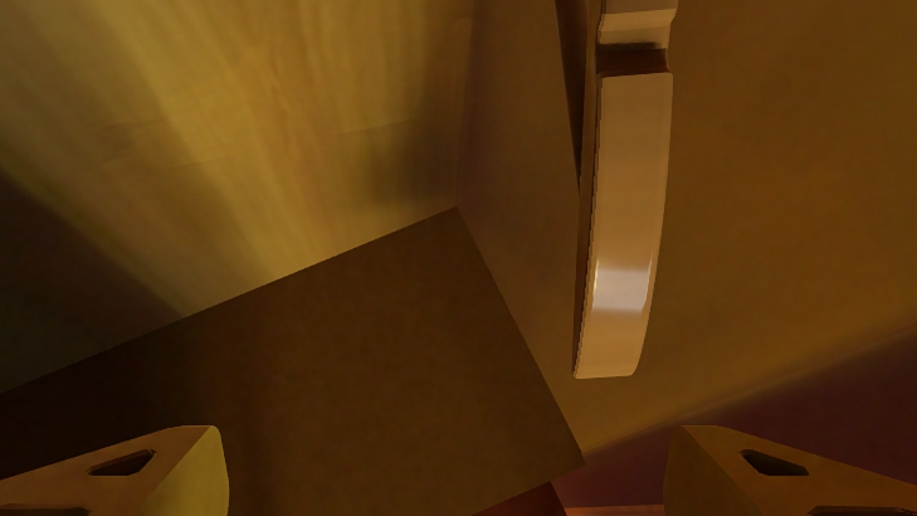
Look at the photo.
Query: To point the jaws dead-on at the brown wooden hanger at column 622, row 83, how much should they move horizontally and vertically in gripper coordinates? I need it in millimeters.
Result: Shift 35 millimeters right and 27 millimeters up.
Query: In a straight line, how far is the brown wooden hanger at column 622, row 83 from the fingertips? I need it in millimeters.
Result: Roughly 80 millimeters.
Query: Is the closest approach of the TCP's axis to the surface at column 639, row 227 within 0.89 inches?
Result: Nope
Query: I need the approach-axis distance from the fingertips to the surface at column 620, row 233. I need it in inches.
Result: Roughly 2 inches.
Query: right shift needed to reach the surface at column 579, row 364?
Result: Yep
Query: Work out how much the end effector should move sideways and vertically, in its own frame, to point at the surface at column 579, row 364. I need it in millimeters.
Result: Shift 31 millimeters right and 36 millimeters down.
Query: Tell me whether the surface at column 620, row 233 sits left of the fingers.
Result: Nope
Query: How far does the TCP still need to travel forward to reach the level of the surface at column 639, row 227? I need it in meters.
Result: Around 0.06 meters to go.
